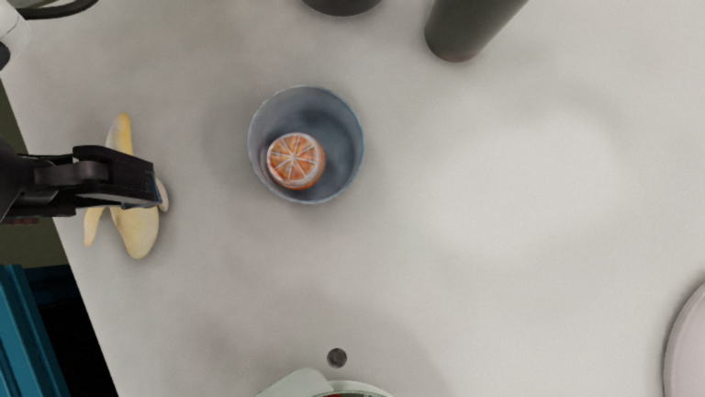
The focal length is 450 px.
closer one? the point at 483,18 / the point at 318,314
The point at 483,18

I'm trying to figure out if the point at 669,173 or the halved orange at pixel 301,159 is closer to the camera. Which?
The halved orange at pixel 301,159

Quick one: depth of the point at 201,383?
Around 45 cm

